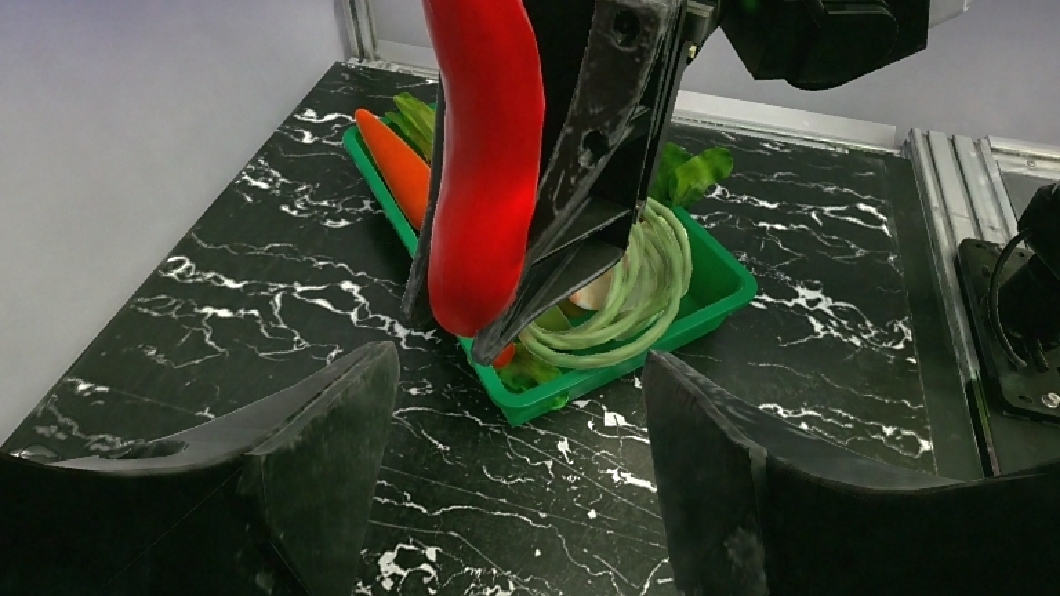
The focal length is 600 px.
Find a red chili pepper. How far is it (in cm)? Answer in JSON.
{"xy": [486, 140], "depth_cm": 14.7}
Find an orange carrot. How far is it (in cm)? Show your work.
Position in the image: (409, 186)
Endpoints: (382, 174), (418, 155)
Apparent size = sqrt((418 - 382)**2 + (174 - 155)**2) = 41 px
Real size ~ 3.8 cm
Depth = focal length * real size / apparent size = 600 * 3.8 / 41 = 55.6 cm
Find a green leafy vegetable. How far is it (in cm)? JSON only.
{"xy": [417, 113], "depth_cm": 61.4}
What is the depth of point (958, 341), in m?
0.561
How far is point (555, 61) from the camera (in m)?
0.201
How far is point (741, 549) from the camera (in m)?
0.088
